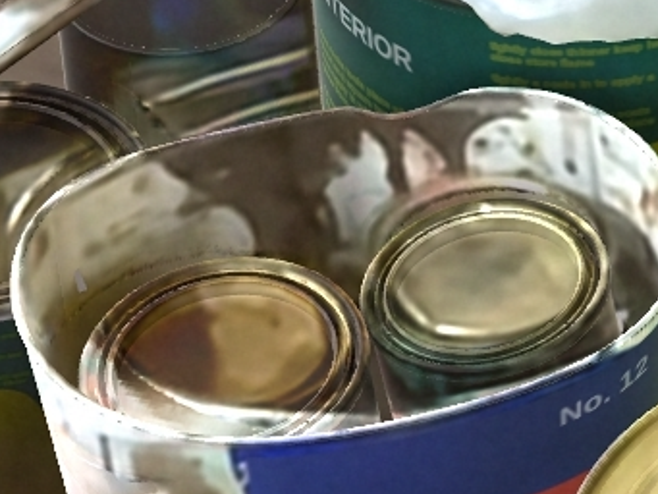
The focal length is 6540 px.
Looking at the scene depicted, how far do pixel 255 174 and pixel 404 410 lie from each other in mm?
109

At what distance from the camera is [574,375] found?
1766 millimetres

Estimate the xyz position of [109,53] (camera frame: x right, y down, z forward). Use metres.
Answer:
(-0.068, -0.060, 2.018)

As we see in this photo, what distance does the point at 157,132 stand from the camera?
2.032 m

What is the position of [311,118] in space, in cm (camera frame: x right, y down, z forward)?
(-0.5, -3.7, 189.2)

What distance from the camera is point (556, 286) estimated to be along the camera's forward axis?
71.75 inches

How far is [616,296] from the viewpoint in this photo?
187.4cm

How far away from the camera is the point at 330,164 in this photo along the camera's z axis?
6.251ft

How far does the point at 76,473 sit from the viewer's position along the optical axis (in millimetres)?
1811

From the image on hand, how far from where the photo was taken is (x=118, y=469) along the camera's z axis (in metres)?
1.783

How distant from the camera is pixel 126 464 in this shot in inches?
70.02

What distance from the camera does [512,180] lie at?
6.123ft

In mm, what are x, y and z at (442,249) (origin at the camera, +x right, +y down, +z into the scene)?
(32, 1, 1843)
